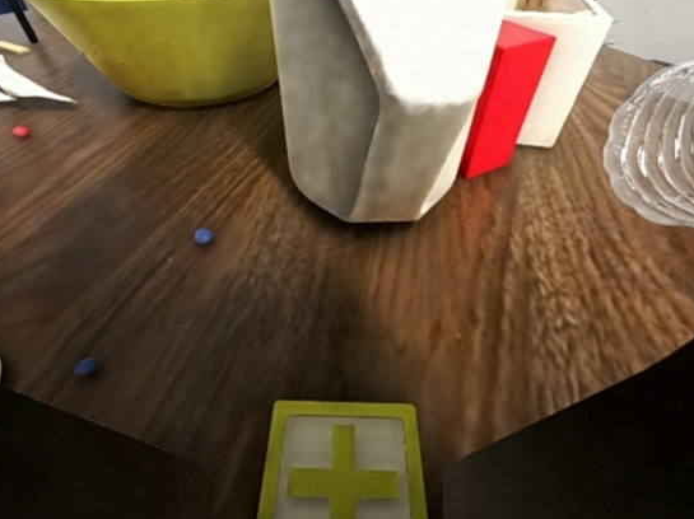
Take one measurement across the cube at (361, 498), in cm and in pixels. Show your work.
Physical span ≈ 2.9 cm
Endpoints: (261, 495), (425, 500)
Apparent span = √((425 − 261)² + (500 − 495)²) = 164 px
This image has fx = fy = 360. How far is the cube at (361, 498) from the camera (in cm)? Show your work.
Distance from the camera = focal length × physical span ÷ apparent span = 360 × 2.9 ÷ 164 = 6.4 cm
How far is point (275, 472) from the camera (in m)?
0.067
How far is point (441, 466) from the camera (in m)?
0.094
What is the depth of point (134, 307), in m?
0.129
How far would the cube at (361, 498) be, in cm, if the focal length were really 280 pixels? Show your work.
Distance from the camera = focal length × physical span ÷ apparent span = 280 × 2.9 ÷ 164 = 5.0 cm
